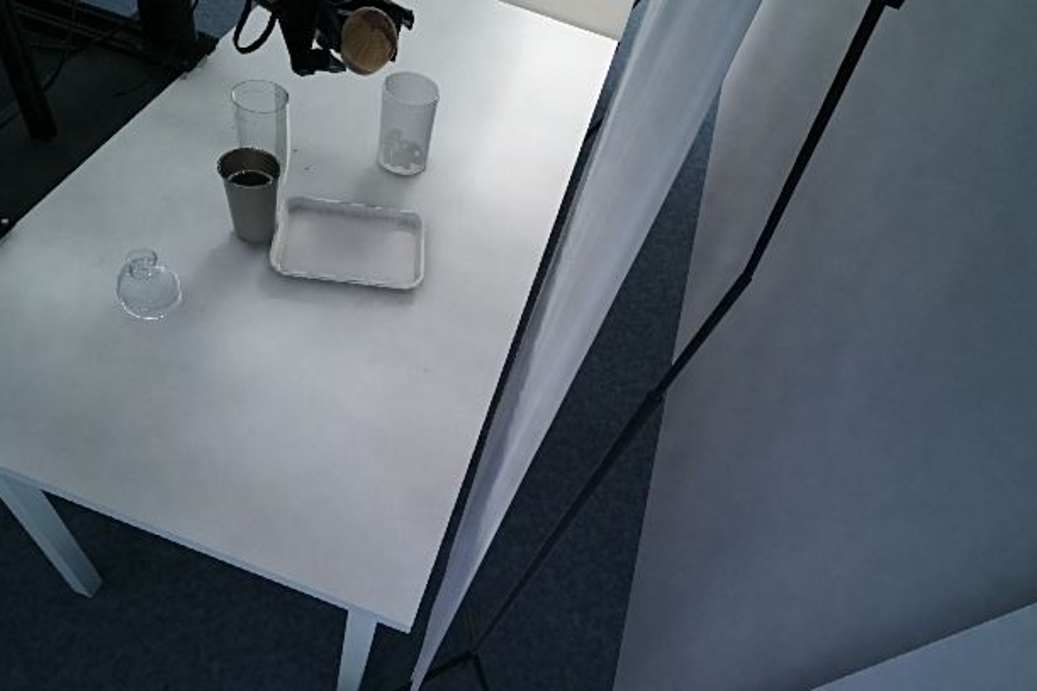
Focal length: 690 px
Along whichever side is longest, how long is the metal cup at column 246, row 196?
About 14.1 cm.
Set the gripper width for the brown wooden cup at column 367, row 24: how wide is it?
Maybe 7.6 cm.
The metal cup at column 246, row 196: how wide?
Roughly 7.2 cm.
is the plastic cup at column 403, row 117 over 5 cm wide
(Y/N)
Y
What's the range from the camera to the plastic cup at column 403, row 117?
Around 115.5 cm.
